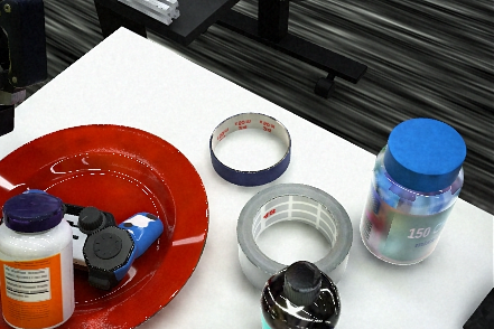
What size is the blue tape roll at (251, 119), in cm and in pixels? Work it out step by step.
Actual size ≈ 8.6 cm
Opposite edges: (209, 149), (291, 149)
Apparent size = 291 - 209 = 82 px
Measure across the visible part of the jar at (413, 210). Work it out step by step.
Actual size ≈ 6.9 cm
Opposite edges: (366, 198), (447, 220)
Apparent size = sqrt((447 - 366)^2 + (220 - 198)^2) = 84 px
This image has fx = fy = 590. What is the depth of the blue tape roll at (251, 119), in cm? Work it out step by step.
Depth = focal length * actual size / apparent size = 590 * 8.6 / 82 = 61.9 cm
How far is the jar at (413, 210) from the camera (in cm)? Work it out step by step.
Depth = focal length * actual size / apparent size = 590 * 6.9 / 84 = 48.5 cm
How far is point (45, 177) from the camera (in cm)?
63.8
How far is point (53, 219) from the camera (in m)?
0.480
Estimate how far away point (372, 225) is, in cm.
52.6
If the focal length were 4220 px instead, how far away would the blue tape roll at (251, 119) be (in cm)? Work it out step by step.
Depth = focal length * actual size / apparent size = 4220 * 8.6 / 82 = 442.6 cm
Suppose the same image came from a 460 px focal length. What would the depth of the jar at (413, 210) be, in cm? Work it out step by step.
Depth = focal length * actual size / apparent size = 460 * 6.9 / 84 = 37.8 cm
